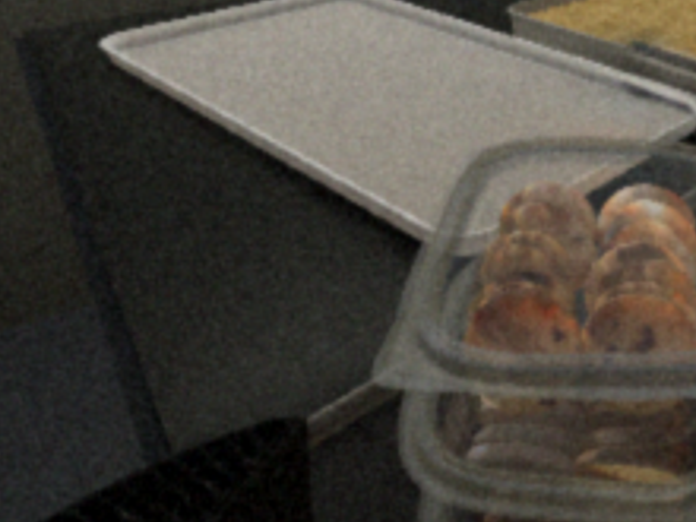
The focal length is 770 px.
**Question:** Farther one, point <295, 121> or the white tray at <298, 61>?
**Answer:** The white tray at <298, 61>.

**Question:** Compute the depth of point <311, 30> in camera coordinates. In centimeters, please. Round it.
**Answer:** Roughly 96 centimeters.

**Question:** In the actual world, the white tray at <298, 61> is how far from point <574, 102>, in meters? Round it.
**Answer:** Roughly 0.31 meters.

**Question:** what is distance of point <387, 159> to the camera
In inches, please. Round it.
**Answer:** Roughly 26 inches.

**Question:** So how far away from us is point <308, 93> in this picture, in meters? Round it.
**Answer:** Roughly 0.79 meters.

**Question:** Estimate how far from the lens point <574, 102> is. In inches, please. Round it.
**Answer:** Roughly 28 inches.

